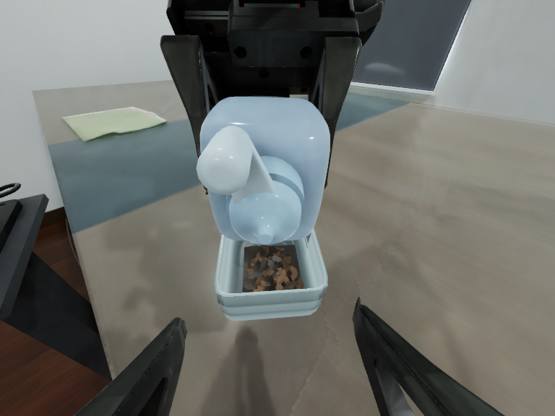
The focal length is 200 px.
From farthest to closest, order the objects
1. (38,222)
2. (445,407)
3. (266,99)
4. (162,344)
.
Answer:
(38,222) > (266,99) > (162,344) > (445,407)

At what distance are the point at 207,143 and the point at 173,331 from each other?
0.074m

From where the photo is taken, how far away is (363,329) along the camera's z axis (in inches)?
3.43

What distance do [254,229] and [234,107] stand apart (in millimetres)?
55

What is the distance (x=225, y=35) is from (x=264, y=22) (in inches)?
1.16

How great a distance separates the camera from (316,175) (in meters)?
0.082

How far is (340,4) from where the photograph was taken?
4.35 inches

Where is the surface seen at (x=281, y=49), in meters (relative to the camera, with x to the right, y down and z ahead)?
(0.002, -0.086, 0.111)

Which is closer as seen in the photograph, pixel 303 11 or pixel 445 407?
pixel 445 407

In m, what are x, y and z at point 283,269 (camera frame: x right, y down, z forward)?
(0.003, 0.033, 0.110)

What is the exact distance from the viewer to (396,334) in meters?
0.074

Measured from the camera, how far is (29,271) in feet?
0.884

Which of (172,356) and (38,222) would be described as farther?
(38,222)

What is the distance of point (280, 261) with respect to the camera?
0.116 meters

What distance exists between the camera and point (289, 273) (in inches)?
4.49

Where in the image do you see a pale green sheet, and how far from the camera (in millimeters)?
(92, 128), 575 millimeters

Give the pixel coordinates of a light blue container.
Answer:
(283, 167)

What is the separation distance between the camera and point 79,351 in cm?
36.1

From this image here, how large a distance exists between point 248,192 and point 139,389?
65 millimetres
